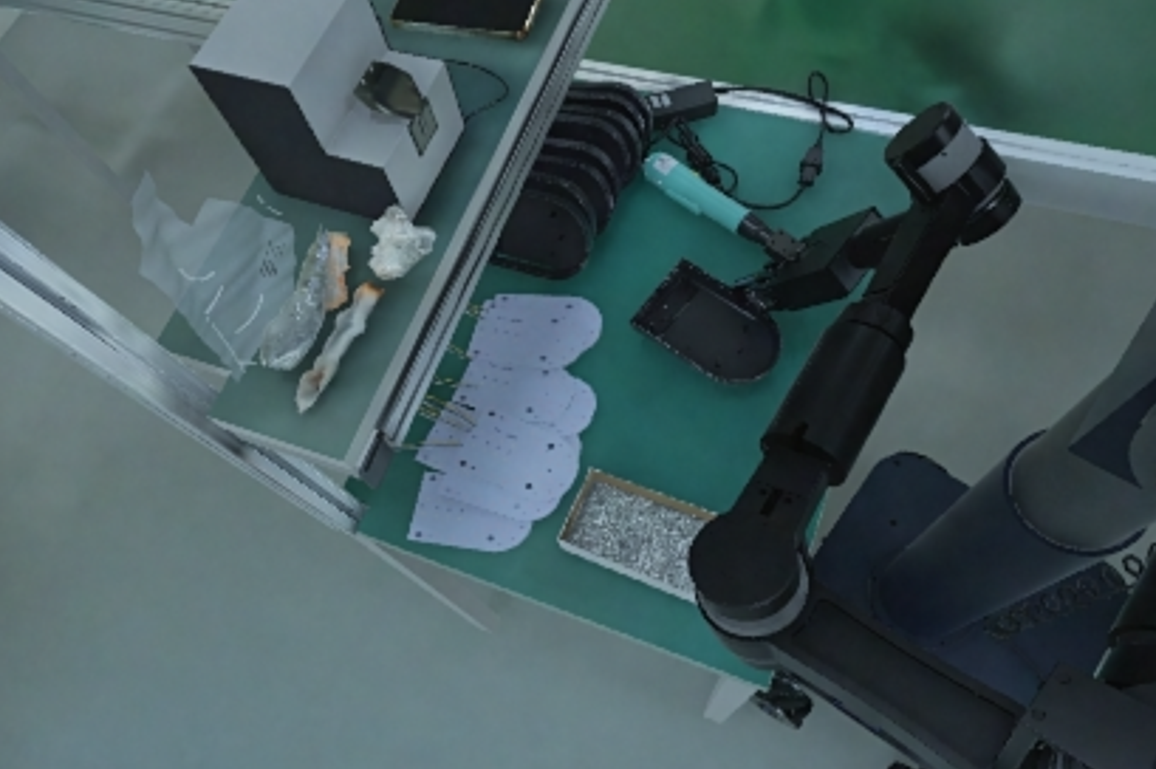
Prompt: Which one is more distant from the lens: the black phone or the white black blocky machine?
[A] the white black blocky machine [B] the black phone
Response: [B]

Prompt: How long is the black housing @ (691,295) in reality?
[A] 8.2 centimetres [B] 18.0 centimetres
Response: [B]

